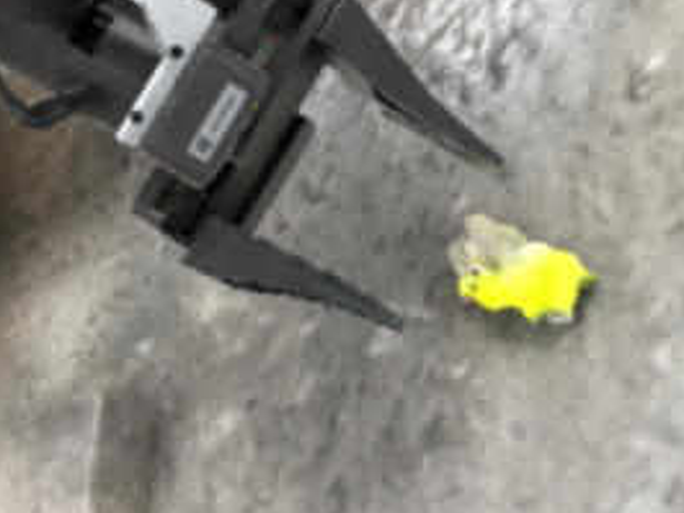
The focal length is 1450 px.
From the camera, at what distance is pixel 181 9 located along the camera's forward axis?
455 millimetres

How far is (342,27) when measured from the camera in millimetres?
511

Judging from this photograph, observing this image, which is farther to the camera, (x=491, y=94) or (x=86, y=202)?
(x=86, y=202)

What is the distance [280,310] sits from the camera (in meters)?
0.660

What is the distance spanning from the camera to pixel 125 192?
0.793 meters

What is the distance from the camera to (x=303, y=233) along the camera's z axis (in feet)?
2.207

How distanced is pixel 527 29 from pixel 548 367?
0.539 ft

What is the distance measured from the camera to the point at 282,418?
628 mm

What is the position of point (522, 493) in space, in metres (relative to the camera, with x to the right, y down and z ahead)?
(0.065, 0.086, 0.525)

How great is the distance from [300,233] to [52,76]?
0.169 meters

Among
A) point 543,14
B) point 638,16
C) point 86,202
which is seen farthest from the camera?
point 86,202

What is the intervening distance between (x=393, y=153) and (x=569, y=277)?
0.465 feet

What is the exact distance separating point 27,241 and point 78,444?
8.71 inches

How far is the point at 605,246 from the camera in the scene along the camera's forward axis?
54.8 centimetres

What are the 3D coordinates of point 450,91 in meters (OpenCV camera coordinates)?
(0.048, -0.074, 0.645)

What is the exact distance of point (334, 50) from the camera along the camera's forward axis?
511 mm

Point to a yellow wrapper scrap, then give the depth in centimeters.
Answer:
(494, 284), 55.1 centimeters
